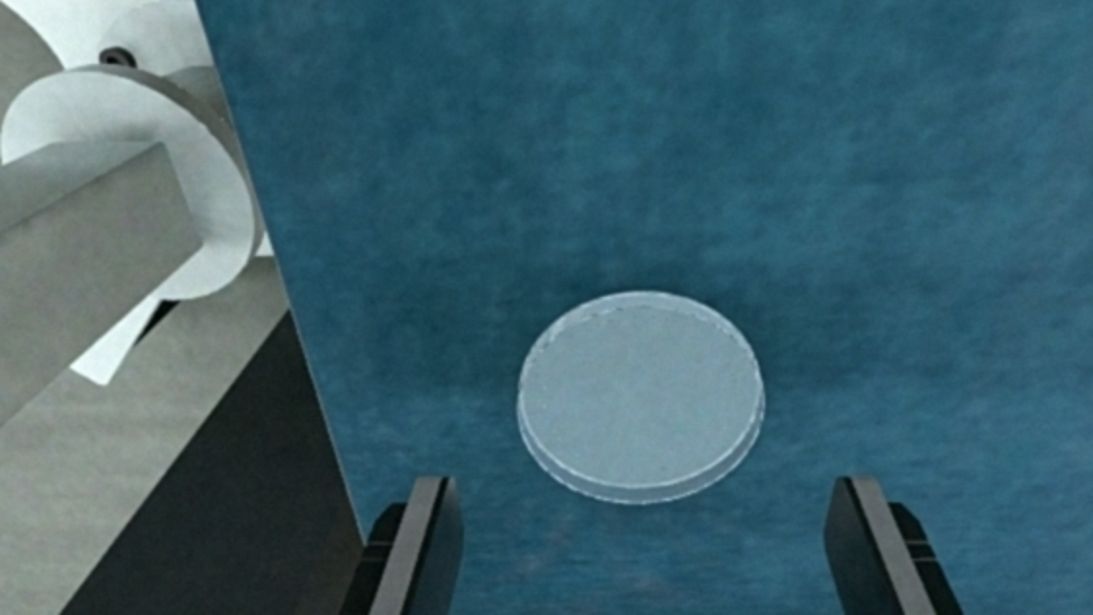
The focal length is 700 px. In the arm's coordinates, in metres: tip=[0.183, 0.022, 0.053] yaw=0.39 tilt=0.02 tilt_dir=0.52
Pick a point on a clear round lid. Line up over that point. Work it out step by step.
Clear round lid: at (643, 392)
Going straight down, the gripper lands at: (638, 404)
Gap right in the picture ~ 0.002 m
Gap up in the picture ~ 0.004 m
Picture right, in the arm's axes = (cos(yaw), sin(yaw)) = (cos(0.39), sin(0.39)) = (0.925, 0.380)
Picture up, in the arm's axes = (-sin(yaw), cos(yaw)) = (-0.380, 0.925)
Move = gap right * picture right + gap up * picture up = 0.002 * (0.925, 0.380) + 0.004 * (-0.380, 0.925) = (0.000, 0.004) m
Target = tip + move = (0.183, 0.022) + (0.000, 0.004) = (0.183, 0.026) m
Length of the move = sqrt(0.000**2 + 0.004**2) = 0.004 m
Already lined up (within 0.02 m)? 0.004 < 0.02, so yes
